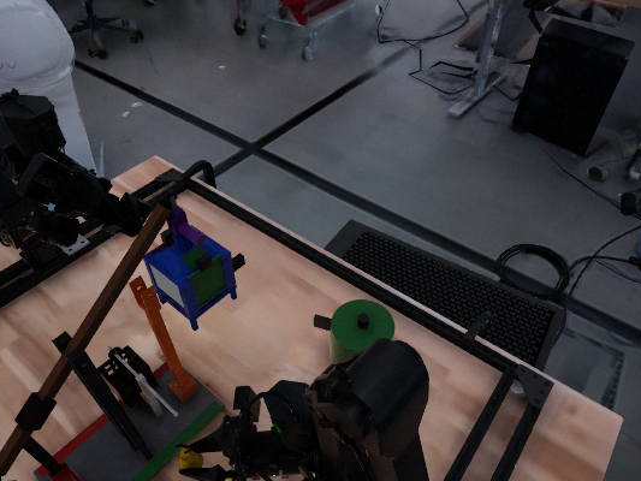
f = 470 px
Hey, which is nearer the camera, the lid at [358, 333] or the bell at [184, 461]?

the bell

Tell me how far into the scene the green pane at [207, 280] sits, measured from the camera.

approx. 63.5 cm

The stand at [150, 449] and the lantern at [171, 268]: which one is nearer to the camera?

the lantern

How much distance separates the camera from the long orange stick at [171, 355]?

approx. 70.2 cm

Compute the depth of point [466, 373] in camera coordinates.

approx. 82.7 cm

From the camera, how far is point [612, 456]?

approx. 153.9 cm

